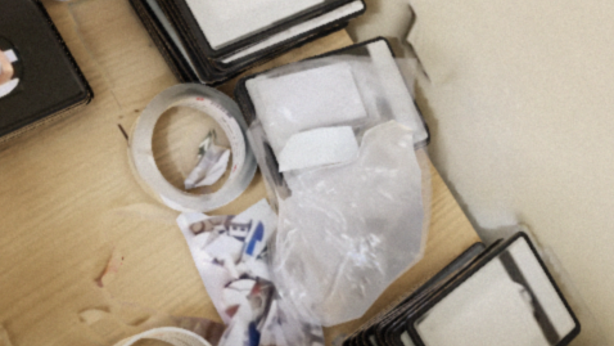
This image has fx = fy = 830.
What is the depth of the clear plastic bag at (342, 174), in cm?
66.1
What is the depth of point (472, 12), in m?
0.702
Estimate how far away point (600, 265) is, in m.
0.728
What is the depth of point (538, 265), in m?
0.720
